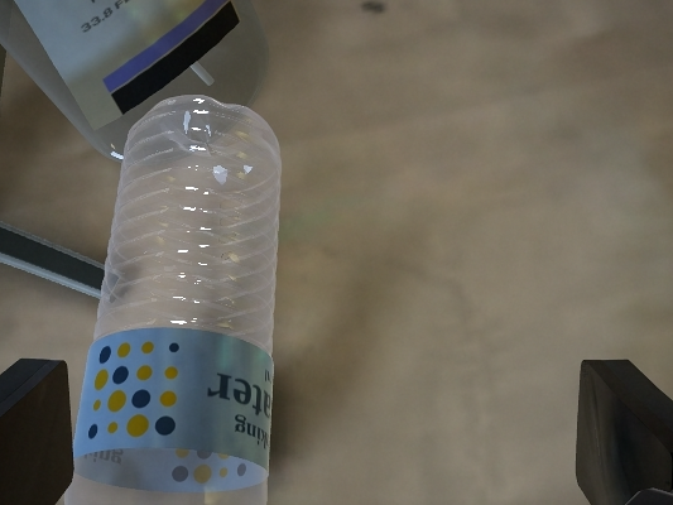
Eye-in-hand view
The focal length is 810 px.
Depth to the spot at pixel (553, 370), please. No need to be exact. Depth: 28 cm.
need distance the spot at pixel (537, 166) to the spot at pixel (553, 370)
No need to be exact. 8 cm or so.
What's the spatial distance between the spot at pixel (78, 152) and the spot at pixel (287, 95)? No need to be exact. That's roughly 10 cm.
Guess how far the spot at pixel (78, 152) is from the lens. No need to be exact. 37 cm.
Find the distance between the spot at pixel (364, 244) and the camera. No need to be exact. 32 cm from the camera.
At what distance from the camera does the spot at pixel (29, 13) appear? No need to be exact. 27 cm.
